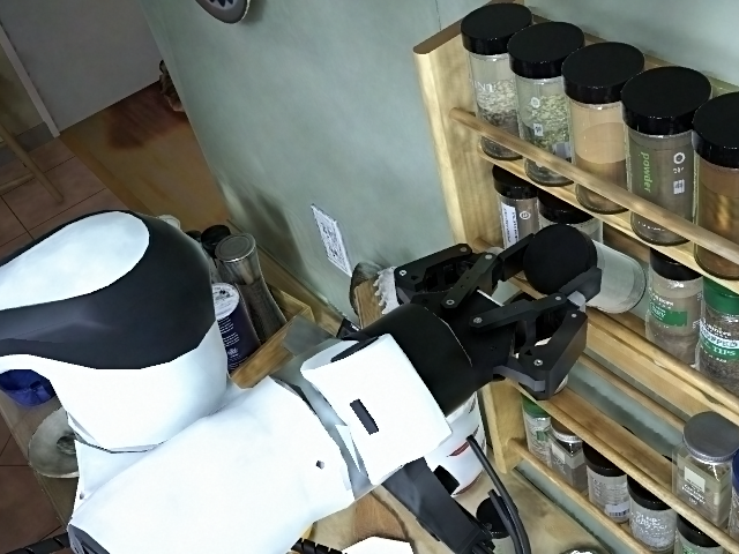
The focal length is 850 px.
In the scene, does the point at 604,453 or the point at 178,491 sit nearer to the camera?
the point at 178,491

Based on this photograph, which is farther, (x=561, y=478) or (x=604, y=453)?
(x=561, y=478)

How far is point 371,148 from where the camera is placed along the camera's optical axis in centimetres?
99.3

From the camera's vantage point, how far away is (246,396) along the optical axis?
19.25 inches

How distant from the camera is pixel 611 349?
775 millimetres

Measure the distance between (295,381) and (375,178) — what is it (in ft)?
1.93

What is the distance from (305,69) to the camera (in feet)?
3.36

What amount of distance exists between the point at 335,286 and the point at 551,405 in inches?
27.03

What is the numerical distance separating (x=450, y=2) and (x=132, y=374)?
16.81 inches

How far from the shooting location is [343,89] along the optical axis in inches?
38.04

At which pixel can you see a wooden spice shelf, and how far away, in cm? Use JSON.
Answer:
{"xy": [611, 443], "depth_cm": 78.0}

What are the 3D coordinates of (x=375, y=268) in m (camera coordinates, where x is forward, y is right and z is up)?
(1.131, 0.008, 0.011)

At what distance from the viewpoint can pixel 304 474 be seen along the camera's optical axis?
451 mm

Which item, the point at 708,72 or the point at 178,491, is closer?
the point at 178,491

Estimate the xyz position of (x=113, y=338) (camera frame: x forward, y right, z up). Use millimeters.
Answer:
(417, -124, -30)

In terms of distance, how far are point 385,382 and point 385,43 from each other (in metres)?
0.49

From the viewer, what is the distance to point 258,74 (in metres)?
1.16

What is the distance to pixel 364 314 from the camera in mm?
1063
